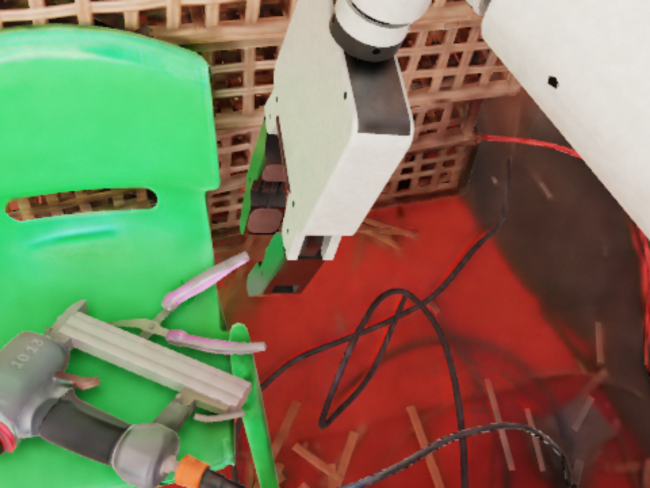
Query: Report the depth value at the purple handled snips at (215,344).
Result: Depth: 0.776 metres.
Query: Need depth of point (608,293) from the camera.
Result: About 1.170 metres.
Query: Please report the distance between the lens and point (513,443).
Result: The camera is 1.031 metres from point (513,443).
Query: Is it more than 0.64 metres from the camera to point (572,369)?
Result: yes
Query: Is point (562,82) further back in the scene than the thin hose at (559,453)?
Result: no
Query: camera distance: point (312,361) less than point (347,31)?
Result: no
